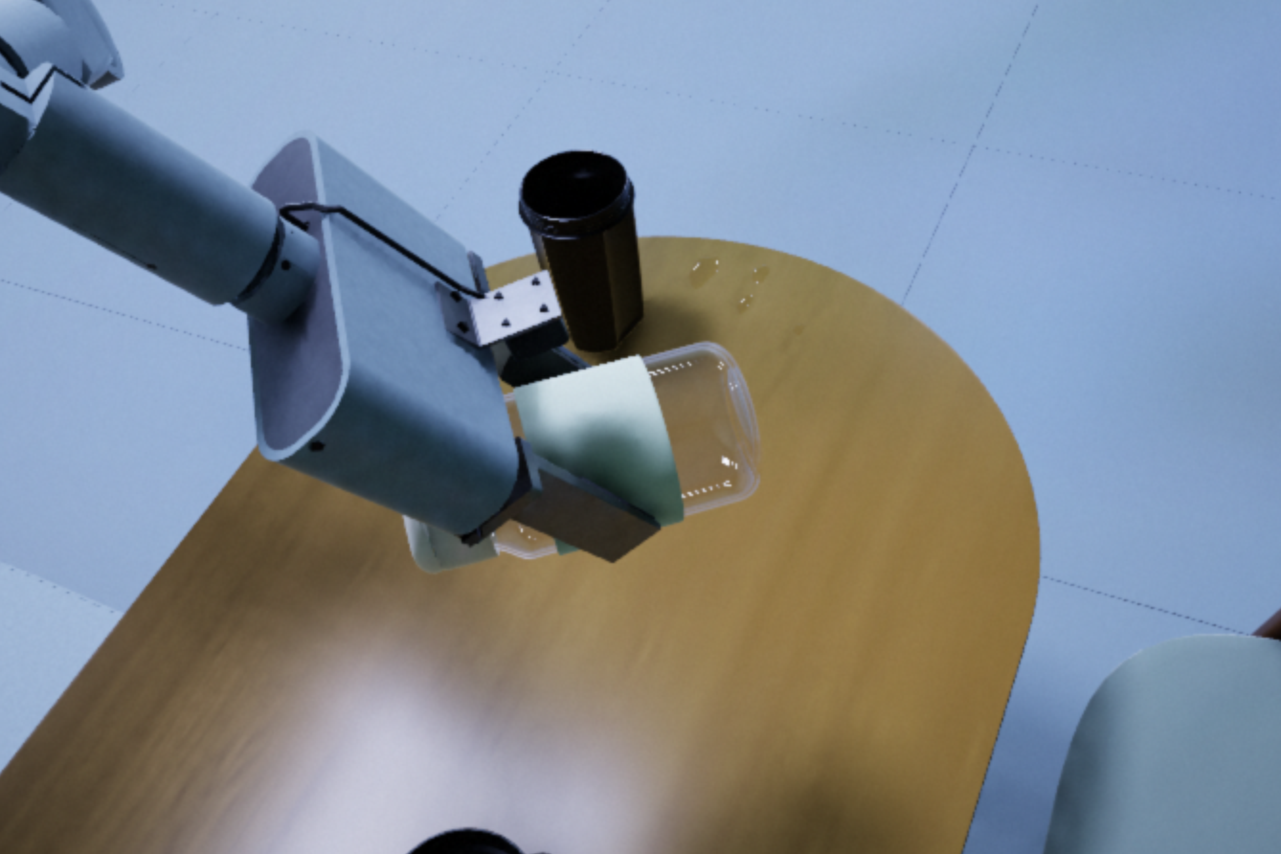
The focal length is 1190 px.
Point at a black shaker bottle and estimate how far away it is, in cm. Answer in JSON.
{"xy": [577, 205], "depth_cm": 93.1}
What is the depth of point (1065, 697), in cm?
138.9
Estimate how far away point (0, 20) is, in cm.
47.0
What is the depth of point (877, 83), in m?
2.118
